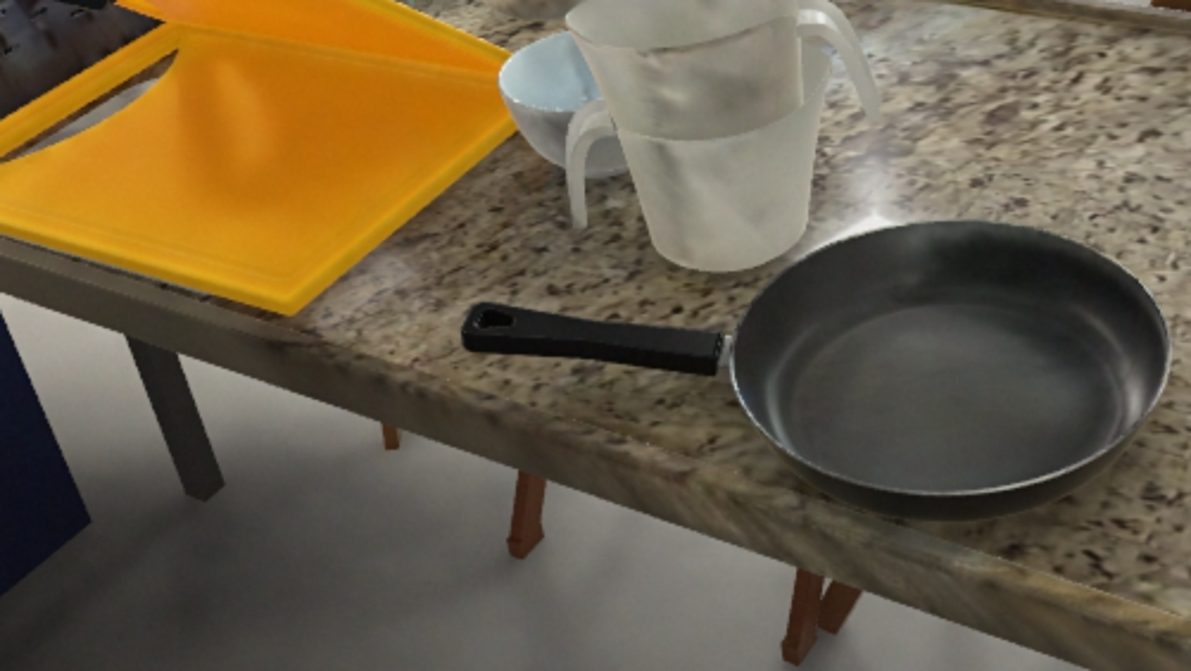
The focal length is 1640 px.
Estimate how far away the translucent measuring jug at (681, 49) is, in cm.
99.4
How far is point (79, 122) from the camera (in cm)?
127.4
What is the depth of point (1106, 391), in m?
0.871
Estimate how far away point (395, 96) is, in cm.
122.4
